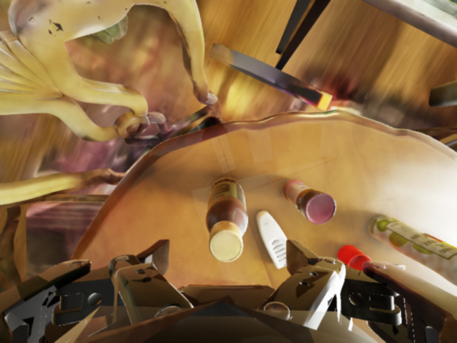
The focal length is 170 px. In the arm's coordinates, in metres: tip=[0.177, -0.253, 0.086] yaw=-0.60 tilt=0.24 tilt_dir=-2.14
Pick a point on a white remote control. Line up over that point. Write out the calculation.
White remote control: at (275, 234)
Going straight down, the gripper lands at: (227, 233)
Offset right in the image ≈ 0.102 m
Offset up in the image ≈ -0.098 m
Image right, in the arm's axes = (cos(yaw), sin(yaw)) = (cos(-0.60), sin(-0.60)) = (0.825, -0.565)
Image up, in the arm's axes = (-sin(yaw), cos(yaw)) = (0.565, 0.825)
Move = offset right · image right + offset up · image up = 0.102 · (0.825, -0.565) + (-0.098) · (0.565, 0.825) = (0.029, -0.138) m
New position = tip + move = (0.177, -0.253) + (0.029, -0.138) = (0.206, -0.391) m
Distance to move = √(0.029² + (-0.138)²) = 0.141 m
Lined up already (within 0.02 m)? 0.141 ≥ 0.02, so no
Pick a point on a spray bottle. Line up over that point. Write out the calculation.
Spray bottle: at (428, 253)
Going straight down, the gripper lands at: (227, 233)
Offset right in the image ≈ 0.313 m
Offset up in the image ≈ -0.083 m
Image right, in the arm's axes = (cos(yaw), sin(yaw)) = (cos(-0.60), sin(-0.60)) = (0.825, -0.565)
Image up, in the arm's axes = (-sin(yaw), cos(yaw)) = (0.565, 0.825)
Move = offset right · image right + offset up · image up = 0.313 · (0.825, -0.565) + (-0.083) · (0.565, 0.825) = (0.211, -0.245) m
New position = tip + move = (0.177, -0.253) + (0.211, -0.245) = (0.388, -0.498) m
Distance to move = √(0.211² + (-0.245)²) = 0.323 m
Lined up already (within 0.02 m)? 0.323 ≥ 0.02, so no
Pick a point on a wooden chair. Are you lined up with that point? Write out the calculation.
Wooden chair: at (39, 81)
Going straight down, the gripper lands at: (227, 233)
Offset right in the image ≈ -0.245 m
Offset up in the image ≈ 0.165 m
Image right, in the arm's axes = (cos(yaw), sin(yaw)) = (cos(-0.60), sin(-0.60)) = (0.825, -0.565)
Image up, in the arm's axes = (-sin(yaw), cos(yaw)) = (0.565, 0.825)
Move = offset right · image right + offset up · image up = -0.245 · (0.825, -0.565) + 0.165 · (0.565, 0.825) = (-0.109, 0.275) m
New position = tip + move = (0.177, -0.253) + (-0.109, 0.275) = (0.068, 0.022) m
Distance to move = √((-0.109)² + 0.275²) = 0.296 m
Lined up (within 0.02 m)? 0.296 ≥ 0.02, so no
